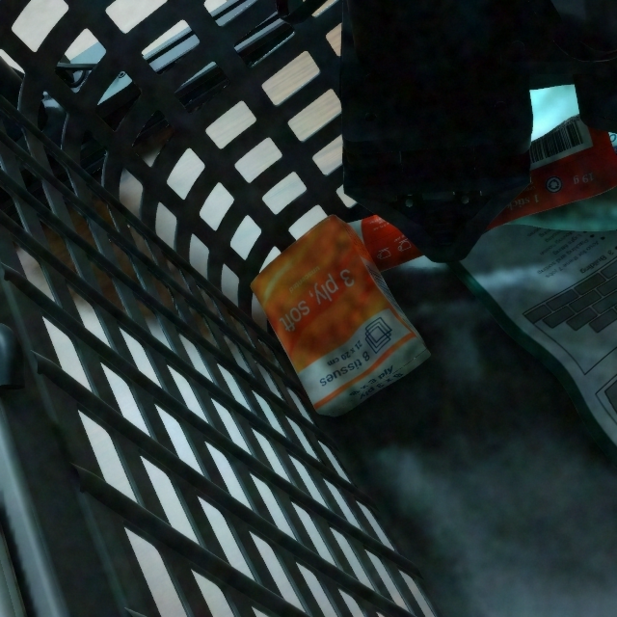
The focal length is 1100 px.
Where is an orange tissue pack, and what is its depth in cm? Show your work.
Pixel: (323, 287)
Opposite edges: (289, 246), (378, 390)
Size in the image = sqrt((378 - 289)^2 + (390 - 246)^2) = 169 px
Physical size ≈ 7.6 cm
Depth = focal length * physical size / size in the image = 1100 * 7.6 / 169 = 49.5 cm
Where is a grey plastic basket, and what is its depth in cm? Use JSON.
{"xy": [491, 534], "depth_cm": 41.8}
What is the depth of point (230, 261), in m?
0.50
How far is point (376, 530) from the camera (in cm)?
47.5
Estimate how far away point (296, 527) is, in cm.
32.5
